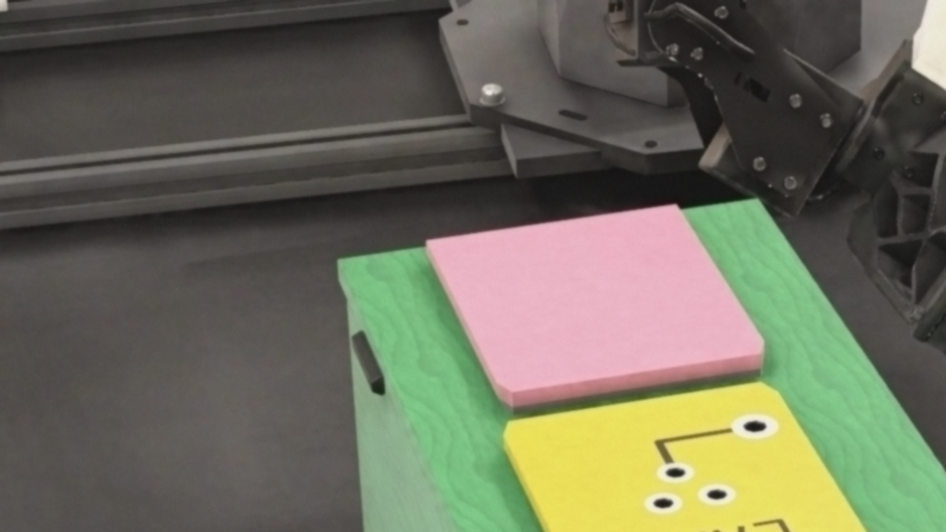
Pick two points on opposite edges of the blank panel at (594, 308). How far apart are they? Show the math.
Real size ≈ 8.1 cm
Edge pixels: (463, 329), (729, 287)
Apparent size = √((729 - 463)² + (329 - 287)²) = 269 px
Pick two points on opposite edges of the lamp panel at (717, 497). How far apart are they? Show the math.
Real size ≈ 8.1 cm
Edge pixels: (543, 528), (833, 478)
Apparent size = √((833 - 543)² + (528 - 478)²) = 294 px
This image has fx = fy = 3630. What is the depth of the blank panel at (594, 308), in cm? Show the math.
Depth = focal length × real size / apparent size = 3630 × 8.1 / 269 = 109.3 cm
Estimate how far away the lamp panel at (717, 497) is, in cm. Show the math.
Depth = focal length × real size / apparent size = 3630 × 8.1 / 294 = 100.0 cm
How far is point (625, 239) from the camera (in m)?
1.113
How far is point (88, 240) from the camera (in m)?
1.411
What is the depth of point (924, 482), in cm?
100.0
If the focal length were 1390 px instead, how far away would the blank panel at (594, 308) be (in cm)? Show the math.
Depth = focal length × real size / apparent size = 1390 × 8.1 / 269 = 41.9 cm
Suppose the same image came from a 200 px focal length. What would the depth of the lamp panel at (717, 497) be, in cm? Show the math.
Depth = focal length × real size / apparent size = 200 × 8.1 / 294 = 5.5 cm
